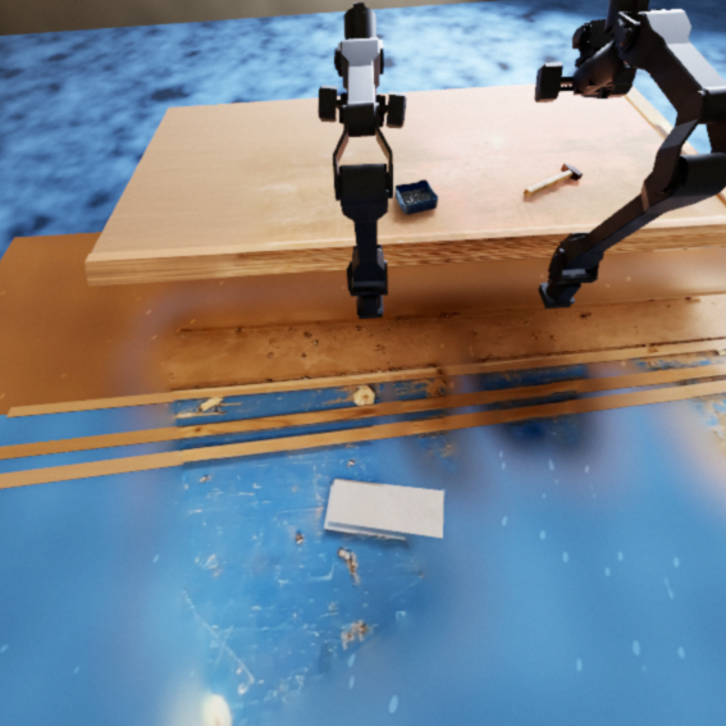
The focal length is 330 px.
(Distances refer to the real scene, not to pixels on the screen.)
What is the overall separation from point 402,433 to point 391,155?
0.735 metres

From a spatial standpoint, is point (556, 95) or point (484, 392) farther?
point (484, 392)

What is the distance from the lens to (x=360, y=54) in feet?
1.590

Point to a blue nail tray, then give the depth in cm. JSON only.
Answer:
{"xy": [411, 210], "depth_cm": 96.4}

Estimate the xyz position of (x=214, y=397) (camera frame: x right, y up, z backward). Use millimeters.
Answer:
(-469, -108, -1051)

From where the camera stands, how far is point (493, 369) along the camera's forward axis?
104.7cm

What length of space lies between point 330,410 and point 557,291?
2.249 ft

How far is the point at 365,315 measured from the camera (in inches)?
31.43

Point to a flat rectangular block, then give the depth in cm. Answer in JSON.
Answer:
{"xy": [416, 506], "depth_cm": 88.8}

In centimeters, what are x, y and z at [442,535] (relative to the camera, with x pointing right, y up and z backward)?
(20.2, -43.7, -85.8)

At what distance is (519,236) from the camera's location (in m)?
0.910

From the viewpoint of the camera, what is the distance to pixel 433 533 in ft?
2.824

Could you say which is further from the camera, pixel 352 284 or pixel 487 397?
pixel 487 397

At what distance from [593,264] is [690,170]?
0.282 meters

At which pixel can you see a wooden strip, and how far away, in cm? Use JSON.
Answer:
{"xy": [106, 466], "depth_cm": 97.7}

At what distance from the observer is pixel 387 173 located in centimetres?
44.6

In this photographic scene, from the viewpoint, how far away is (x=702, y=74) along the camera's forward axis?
416 mm

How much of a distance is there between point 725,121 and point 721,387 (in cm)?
92.0

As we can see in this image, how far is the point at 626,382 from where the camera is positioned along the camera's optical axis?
1.010 meters

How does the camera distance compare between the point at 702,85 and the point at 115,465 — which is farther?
the point at 115,465
